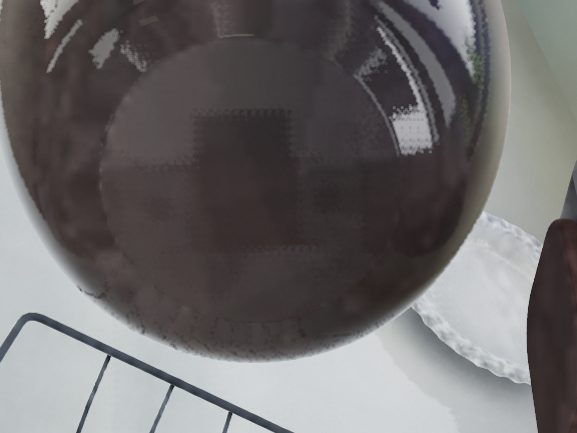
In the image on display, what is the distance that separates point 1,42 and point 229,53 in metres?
0.05

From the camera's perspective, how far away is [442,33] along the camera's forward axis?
13.5 centimetres

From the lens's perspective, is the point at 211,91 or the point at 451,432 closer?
the point at 211,91

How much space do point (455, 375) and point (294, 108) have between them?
1.525ft

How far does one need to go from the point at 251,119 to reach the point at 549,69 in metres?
0.84

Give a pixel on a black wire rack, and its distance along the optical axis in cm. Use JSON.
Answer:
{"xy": [32, 316], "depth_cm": 38.3}

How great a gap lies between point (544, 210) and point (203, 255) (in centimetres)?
63.4

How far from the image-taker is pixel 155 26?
12.7 cm

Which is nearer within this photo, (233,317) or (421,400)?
(233,317)

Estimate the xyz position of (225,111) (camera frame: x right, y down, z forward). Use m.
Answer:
(-0.009, -0.015, 0.131)

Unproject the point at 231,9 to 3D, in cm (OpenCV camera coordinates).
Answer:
(-0.8, -2.8, 12.6)

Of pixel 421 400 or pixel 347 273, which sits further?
pixel 421 400

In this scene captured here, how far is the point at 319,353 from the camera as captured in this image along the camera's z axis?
157 millimetres

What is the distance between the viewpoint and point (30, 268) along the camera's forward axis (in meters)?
0.51

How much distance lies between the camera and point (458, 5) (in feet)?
0.46

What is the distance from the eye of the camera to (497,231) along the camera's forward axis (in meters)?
0.66

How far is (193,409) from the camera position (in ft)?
1.58

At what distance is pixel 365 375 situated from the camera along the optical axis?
21.38 inches
